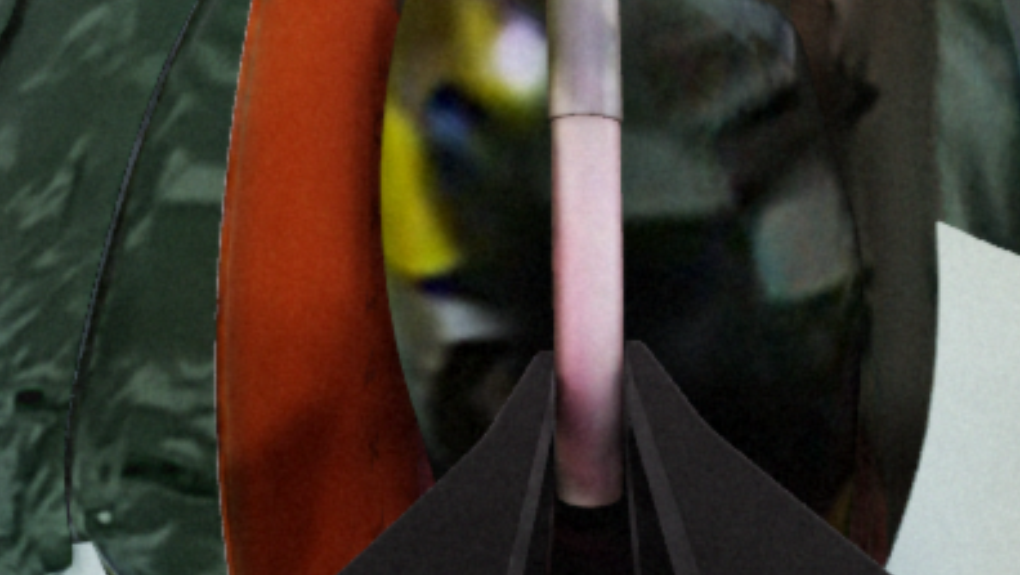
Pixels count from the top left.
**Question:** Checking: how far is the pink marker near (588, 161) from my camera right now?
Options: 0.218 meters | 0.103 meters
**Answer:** 0.103 meters

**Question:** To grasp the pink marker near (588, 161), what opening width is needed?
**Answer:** 0.012 meters

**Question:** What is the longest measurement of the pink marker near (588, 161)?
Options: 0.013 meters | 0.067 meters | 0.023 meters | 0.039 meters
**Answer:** 0.067 meters

